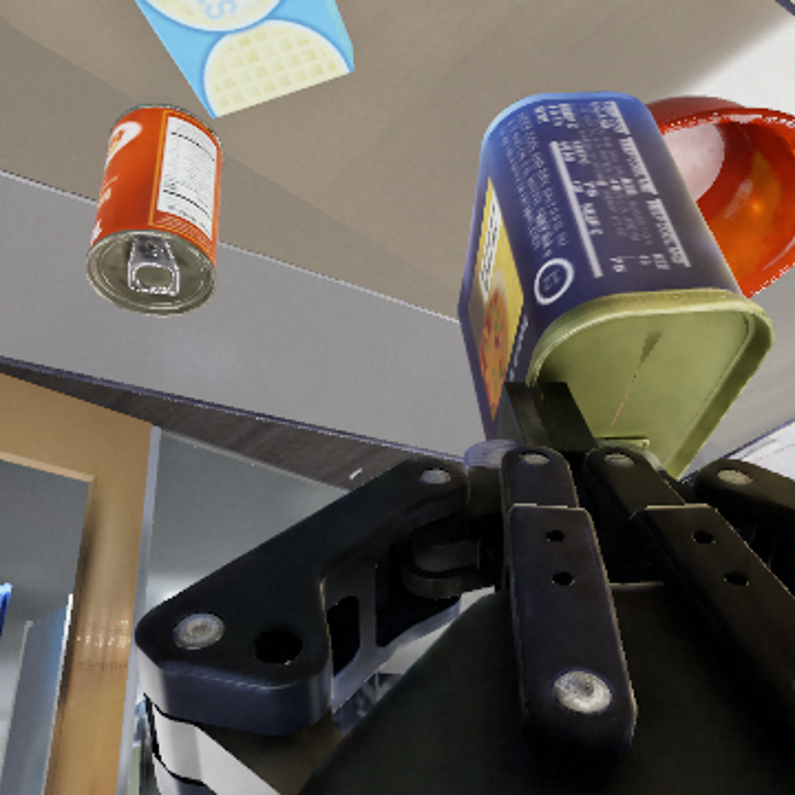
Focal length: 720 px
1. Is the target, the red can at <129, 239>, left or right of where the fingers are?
left
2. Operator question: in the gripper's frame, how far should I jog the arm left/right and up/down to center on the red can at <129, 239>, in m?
left: 0.143 m / up: 0.015 m
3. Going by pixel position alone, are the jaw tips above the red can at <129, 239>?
no
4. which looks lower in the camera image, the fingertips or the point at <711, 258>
the fingertips
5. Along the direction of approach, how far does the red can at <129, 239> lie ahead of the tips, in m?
about 0.149 m
